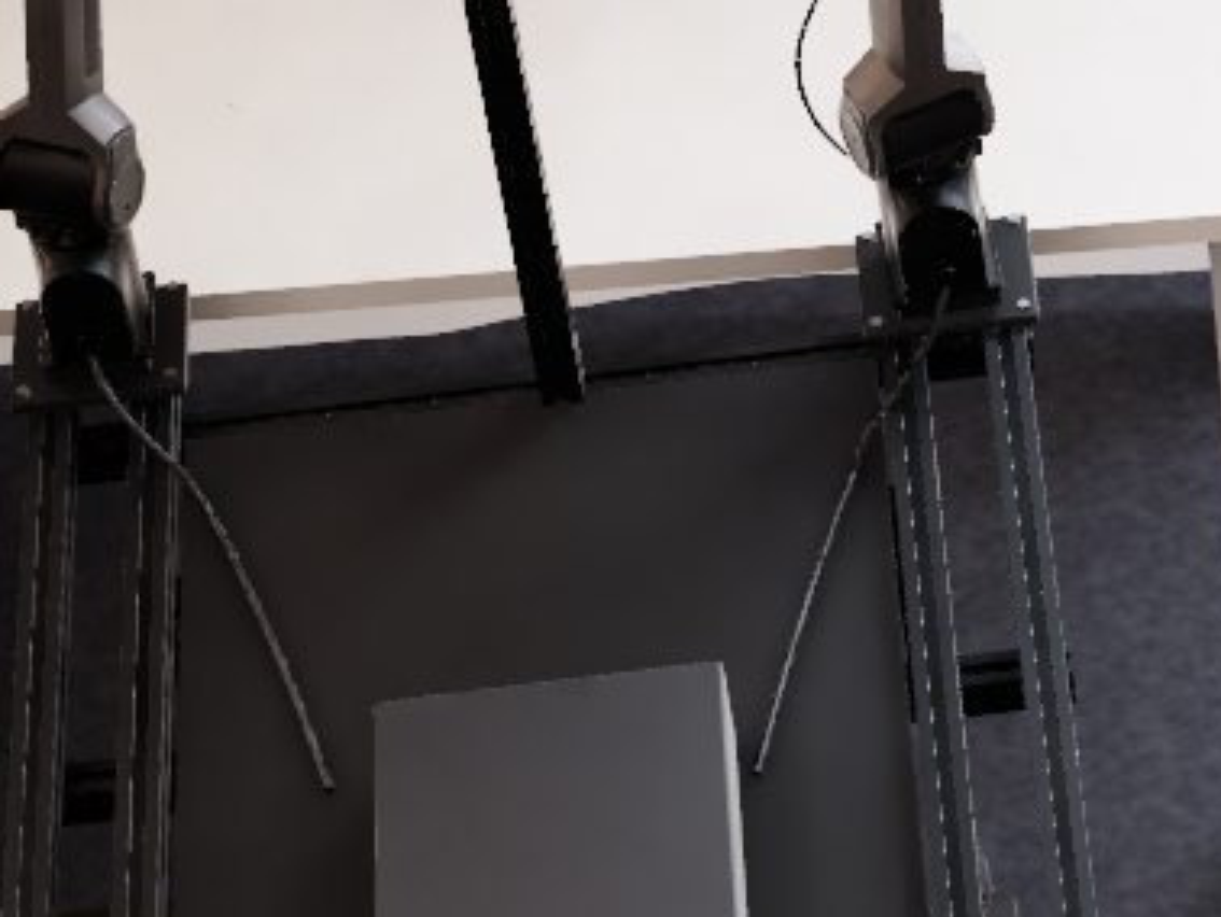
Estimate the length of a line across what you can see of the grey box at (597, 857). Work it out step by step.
Actual span ~ 23.5 cm
Edge pixels: (375, 884), (742, 840)
Apparent span = sqrt((742 - 375)**2 + (884 - 840)**2) = 370 px
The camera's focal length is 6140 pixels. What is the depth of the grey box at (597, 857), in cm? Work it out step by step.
Distance = focal length * actual span / apparent span = 6140 * 23.5 / 370 = 390.0 cm
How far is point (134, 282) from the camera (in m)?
4.308
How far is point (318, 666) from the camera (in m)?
4.151
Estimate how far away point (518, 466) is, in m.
4.278
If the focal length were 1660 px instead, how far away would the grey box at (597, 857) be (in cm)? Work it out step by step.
Distance = focal length * actual span / apparent span = 1660 * 23.5 / 370 = 105.4 cm
